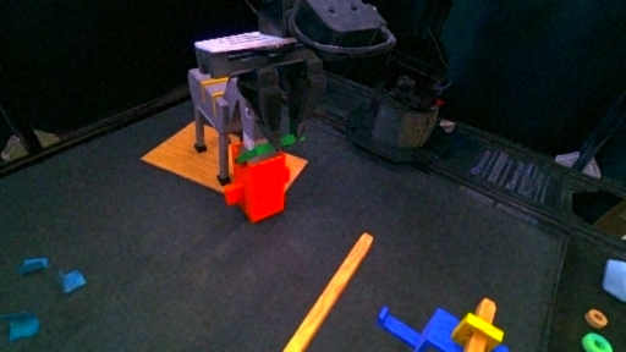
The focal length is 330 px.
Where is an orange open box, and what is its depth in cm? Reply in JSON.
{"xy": [264, 165], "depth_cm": 42.7}
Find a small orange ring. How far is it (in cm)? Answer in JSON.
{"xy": [600, 320], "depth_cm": 58.9}
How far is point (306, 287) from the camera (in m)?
0.419
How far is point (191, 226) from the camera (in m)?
0.474
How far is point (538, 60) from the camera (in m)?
0.619
